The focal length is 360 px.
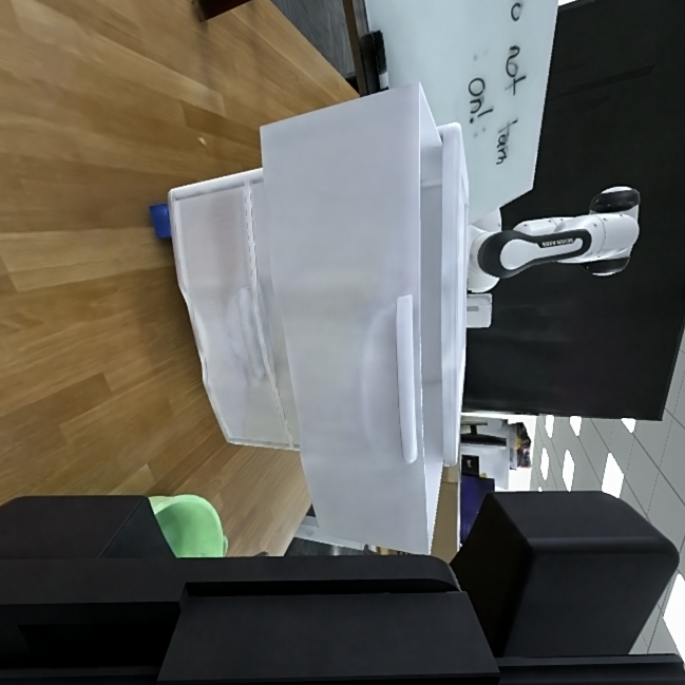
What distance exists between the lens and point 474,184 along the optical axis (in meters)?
0.70

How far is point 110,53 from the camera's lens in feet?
1.18

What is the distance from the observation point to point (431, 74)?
1.822 feet

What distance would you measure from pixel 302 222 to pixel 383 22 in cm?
45.9

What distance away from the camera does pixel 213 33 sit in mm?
512

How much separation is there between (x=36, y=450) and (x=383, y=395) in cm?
28.0

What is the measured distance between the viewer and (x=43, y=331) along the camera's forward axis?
276mm

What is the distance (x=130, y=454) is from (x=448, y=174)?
37.2cm

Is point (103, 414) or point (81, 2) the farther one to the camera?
point (81, 2)

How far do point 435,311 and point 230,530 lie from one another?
1.364ft

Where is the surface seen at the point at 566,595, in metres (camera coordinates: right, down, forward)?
(0.028, 0.033, 0.043)

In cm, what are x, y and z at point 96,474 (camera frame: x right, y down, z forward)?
(-22.7, 12.5, 30.3)

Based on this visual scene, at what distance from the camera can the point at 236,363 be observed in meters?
0.35

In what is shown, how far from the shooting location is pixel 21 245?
0.883 feet

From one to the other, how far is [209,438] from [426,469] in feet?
0.95

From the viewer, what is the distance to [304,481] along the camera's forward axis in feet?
2.33

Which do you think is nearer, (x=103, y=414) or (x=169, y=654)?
(x=169, y=654)

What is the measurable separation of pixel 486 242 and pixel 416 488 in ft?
2.49

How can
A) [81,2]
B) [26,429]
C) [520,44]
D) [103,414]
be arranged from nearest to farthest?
1. [26,429]
2. [103,414]
3. [81,2]
4. [520,44]

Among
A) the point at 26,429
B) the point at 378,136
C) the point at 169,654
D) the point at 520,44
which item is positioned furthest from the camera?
the point at 520,44

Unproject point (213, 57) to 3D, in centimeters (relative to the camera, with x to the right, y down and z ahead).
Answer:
(-17.3, -36.2, 50.9)

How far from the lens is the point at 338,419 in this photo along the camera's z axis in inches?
7.90

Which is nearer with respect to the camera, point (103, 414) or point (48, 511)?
point (48, 511)
